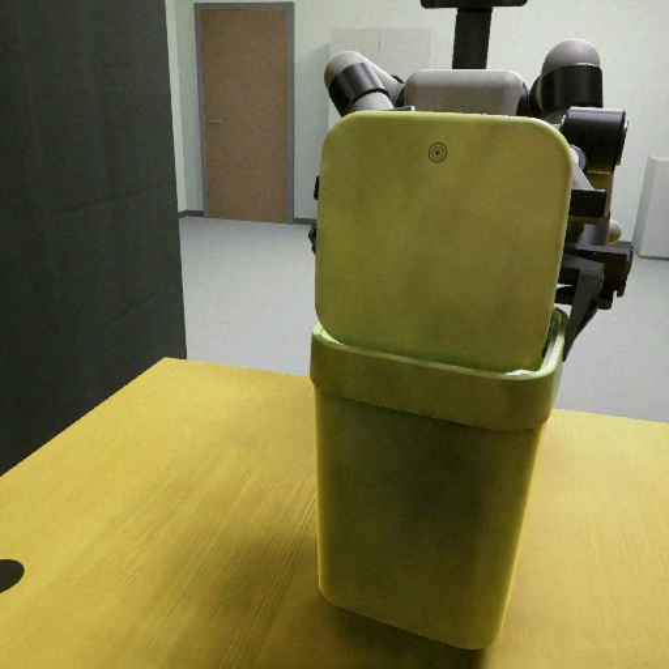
Prompt: From where this photo was taken, how far away is the yellow-green garbage bin at 459,414?
Response: Depth: 20.0 inches.

Prompt: Can you tell me which is farther away, point 124,333 or point 444,285?
Response: Point 124,333 is farther.

Prompt: Say the depth of point 480,273.
Response: Its depth is about 19.1 inches.

Prompt: depth from camera for point 116,45
Response: Roughly 75.5 inches.

